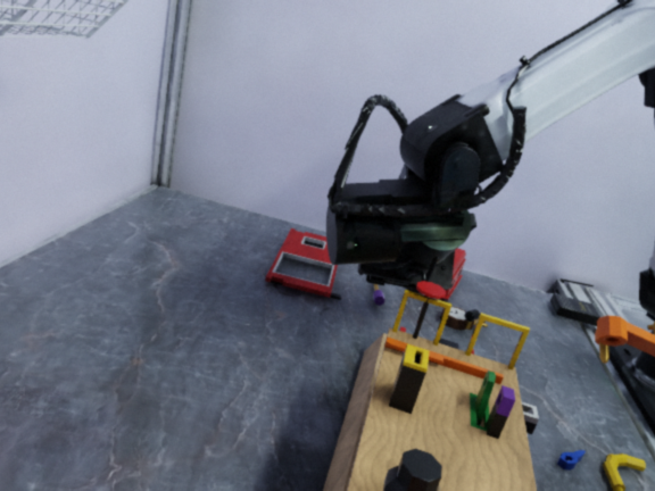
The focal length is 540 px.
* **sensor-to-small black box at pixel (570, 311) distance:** 80 centimetres
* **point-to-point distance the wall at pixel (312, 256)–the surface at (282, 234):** 10 centimetres
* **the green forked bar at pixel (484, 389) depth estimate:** 39 centimetres
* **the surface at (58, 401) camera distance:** 42 centimetres
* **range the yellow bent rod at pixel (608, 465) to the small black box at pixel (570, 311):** 33 centimetres
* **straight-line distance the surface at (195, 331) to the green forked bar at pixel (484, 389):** 30 centimetres
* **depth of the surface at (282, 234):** 86 centimetres
